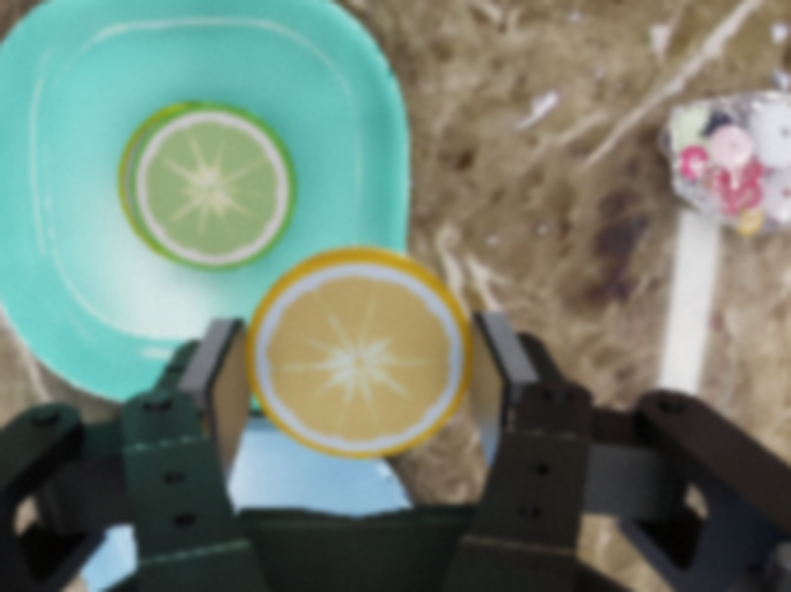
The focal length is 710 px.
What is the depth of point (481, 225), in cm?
22.6
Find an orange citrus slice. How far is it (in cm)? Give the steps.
Pixel: (369, 359)
Endpoints: (282, 276), (435, 430)
Size in pixels = sqrt((435 - 282)**2 + (430 - 276)**2) = 217 px
Real size ~ 4.9 cm
Distance from the camera = focal length * real size / size in pixels = 710 * 4.9 / 217 = 16.0 cm
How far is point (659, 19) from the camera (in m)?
0.20
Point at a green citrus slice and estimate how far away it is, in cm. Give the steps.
Pixel: (225, 162)
Endpoints: (130, 185), (297, 185)
Size in pixels = 297 - 130 = 167 px
Real size ~ 5.0 cm
Distance from the camera = focal length * real size / size in pixels = 710 * 5.0 / 167 = 21.3 cm
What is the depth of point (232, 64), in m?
0.21
